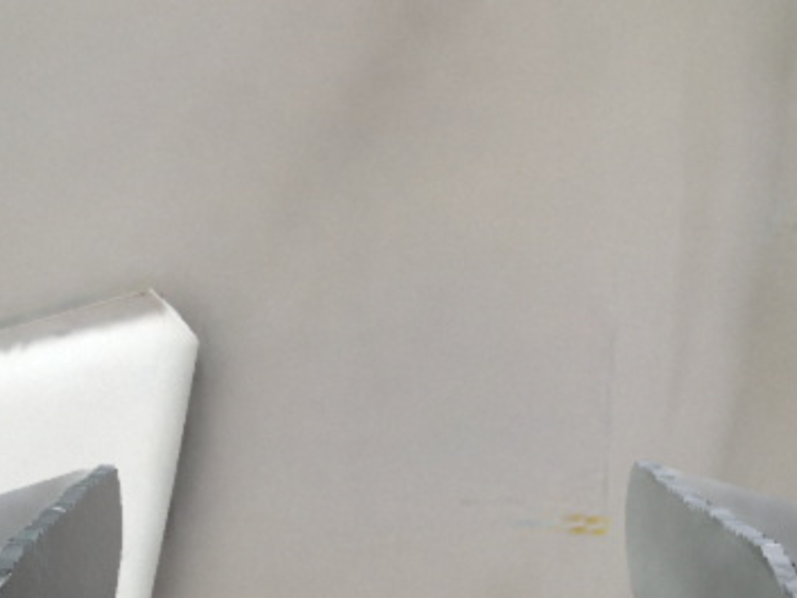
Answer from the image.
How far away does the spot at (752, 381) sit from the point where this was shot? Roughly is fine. 10 in
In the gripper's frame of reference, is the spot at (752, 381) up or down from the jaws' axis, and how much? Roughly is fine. 1 in down
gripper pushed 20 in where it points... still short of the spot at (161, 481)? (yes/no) No
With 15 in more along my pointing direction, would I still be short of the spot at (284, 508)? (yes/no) No
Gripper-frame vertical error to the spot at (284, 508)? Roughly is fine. 2 in down
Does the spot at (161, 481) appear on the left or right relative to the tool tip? Left
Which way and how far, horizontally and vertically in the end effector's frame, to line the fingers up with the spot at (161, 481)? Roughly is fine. 1 in left and 2 in down
